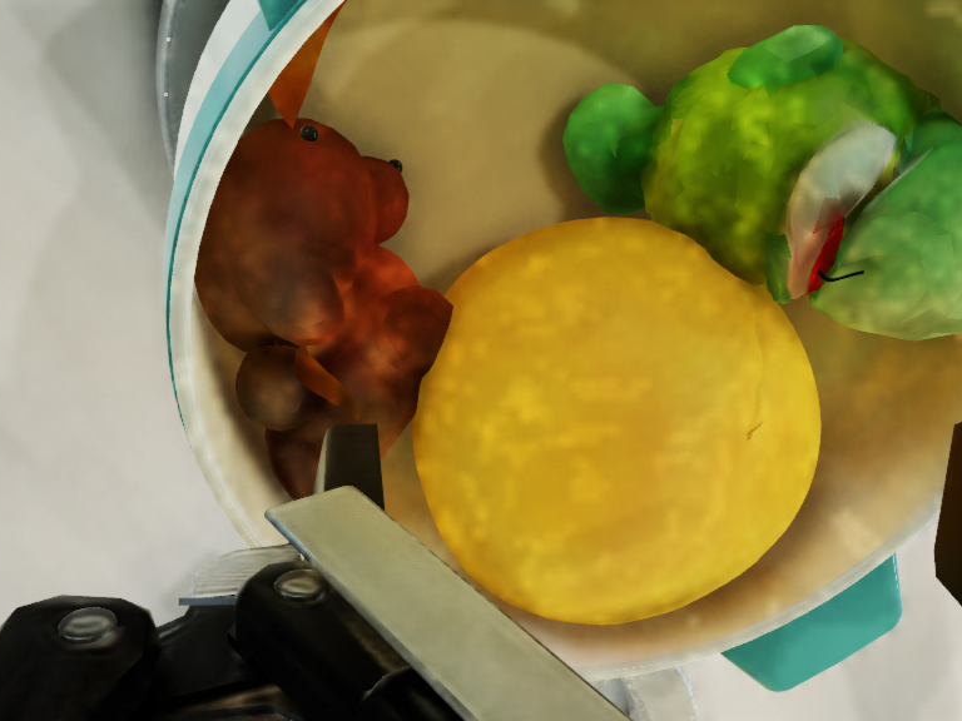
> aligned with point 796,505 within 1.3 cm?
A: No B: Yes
A
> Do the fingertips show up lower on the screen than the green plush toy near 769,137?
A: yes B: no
A
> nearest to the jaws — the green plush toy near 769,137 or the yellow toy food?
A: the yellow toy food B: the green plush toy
A
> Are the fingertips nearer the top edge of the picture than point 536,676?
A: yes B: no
A
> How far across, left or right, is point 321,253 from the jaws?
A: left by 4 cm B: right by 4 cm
A
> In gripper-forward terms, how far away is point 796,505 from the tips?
2 cm.
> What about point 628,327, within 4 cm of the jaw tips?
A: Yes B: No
A
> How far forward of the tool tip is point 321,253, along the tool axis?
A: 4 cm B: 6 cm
A
